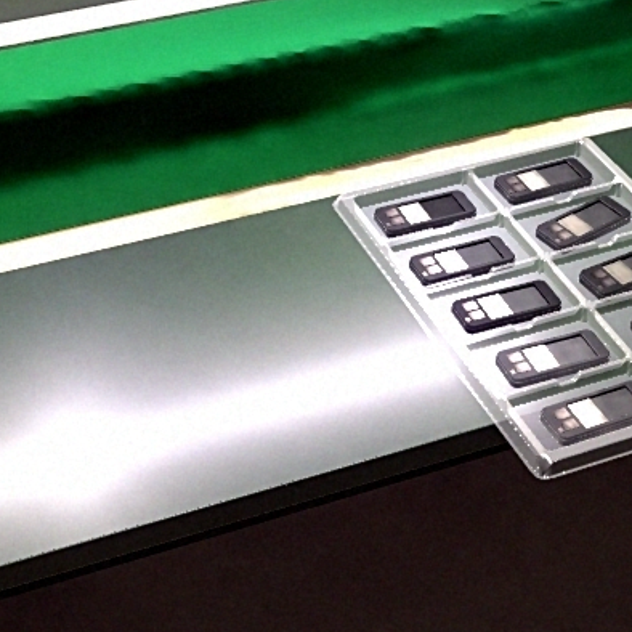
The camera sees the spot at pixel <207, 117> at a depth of 1.89m.
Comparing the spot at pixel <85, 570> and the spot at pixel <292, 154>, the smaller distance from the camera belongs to the spot at pixel <292, 154>.
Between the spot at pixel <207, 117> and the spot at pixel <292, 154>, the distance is 0.13m.
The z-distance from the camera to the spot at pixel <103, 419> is 1.48m.
